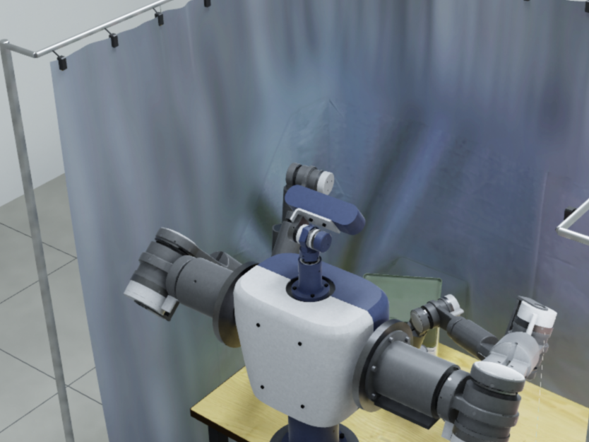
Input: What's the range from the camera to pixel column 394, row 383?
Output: 2.10 m.
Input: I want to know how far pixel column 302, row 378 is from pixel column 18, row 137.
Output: 0.77 m.
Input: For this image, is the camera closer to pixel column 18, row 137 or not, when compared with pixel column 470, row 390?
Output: Nope.
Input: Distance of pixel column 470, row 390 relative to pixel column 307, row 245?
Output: 0.39 m.
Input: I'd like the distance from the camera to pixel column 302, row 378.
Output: 2.18 m.
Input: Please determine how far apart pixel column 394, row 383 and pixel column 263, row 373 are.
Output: 0.28 m.
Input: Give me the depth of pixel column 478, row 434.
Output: 2.01 m.
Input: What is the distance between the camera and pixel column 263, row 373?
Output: 2.25 m.
